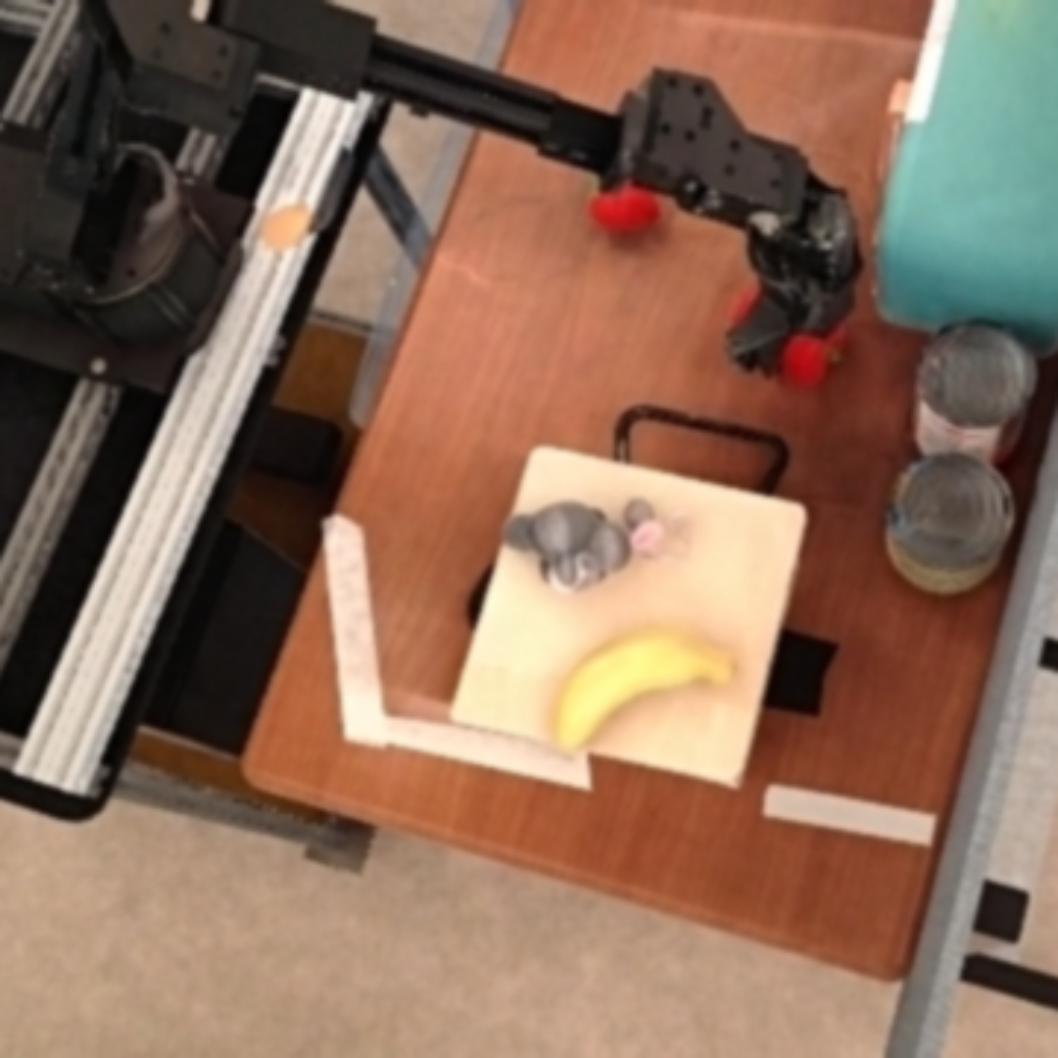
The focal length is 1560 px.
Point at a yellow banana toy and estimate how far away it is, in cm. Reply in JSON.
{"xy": [606, 671], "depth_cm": 75.8}
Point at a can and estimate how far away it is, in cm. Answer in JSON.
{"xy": [930, 545], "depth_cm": 84.1}
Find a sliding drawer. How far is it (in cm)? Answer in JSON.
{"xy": [695, 424], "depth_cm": 88.1}
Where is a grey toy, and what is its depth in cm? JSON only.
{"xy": [598, 545], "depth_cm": 77.0}
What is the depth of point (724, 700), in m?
0.777
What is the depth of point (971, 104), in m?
0.800
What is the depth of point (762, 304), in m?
0.843
